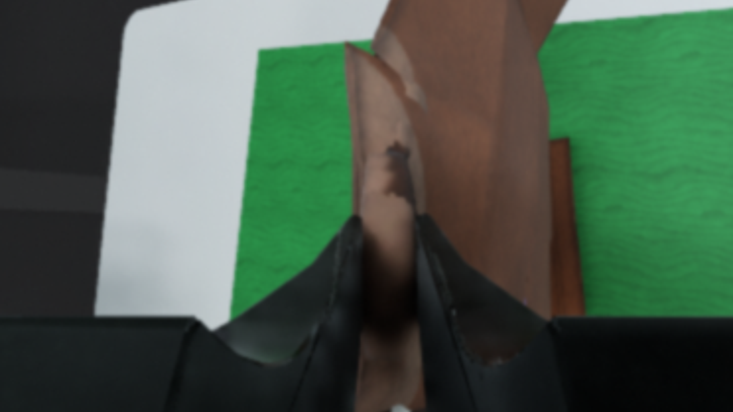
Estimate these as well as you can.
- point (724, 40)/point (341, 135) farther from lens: Point (341, 135).
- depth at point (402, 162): 15 cm.
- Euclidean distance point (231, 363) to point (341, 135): 57 cm.
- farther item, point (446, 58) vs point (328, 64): Point (328, 64).
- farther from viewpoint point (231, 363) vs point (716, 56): Point (716, 56).
